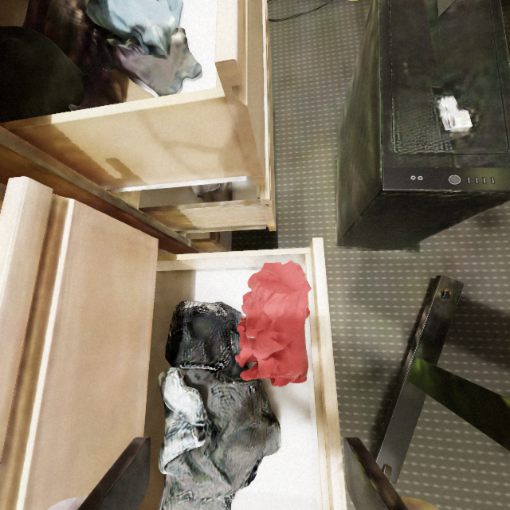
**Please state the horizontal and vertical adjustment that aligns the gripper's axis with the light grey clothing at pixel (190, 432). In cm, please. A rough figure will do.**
Left by 11 cm and down by 18 cm.

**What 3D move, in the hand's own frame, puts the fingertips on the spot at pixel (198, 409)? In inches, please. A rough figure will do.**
Left by 4 in, down by 6 in and forward by 12 in.

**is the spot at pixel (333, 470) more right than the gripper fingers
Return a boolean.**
True

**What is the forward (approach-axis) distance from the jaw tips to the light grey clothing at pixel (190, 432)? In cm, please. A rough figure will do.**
31 cm.

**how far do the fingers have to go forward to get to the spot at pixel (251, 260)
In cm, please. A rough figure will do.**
37 cm.

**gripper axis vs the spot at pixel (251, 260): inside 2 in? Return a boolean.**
False

